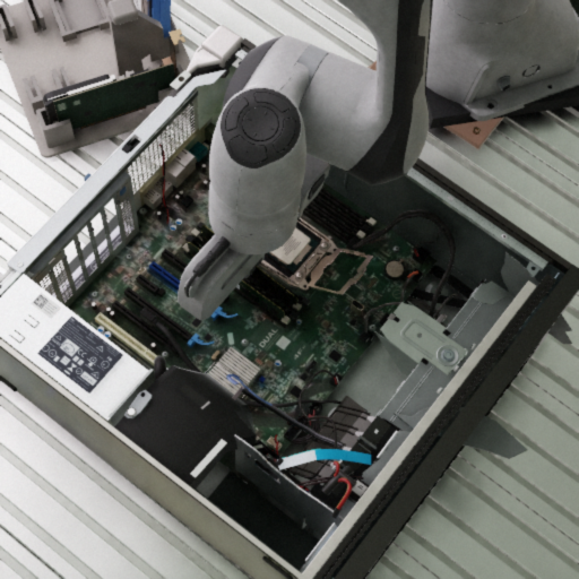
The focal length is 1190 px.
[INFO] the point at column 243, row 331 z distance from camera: 1.30 m
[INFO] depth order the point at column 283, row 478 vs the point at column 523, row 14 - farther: the point at column 523, row 14
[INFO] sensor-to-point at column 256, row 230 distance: 1.12 m
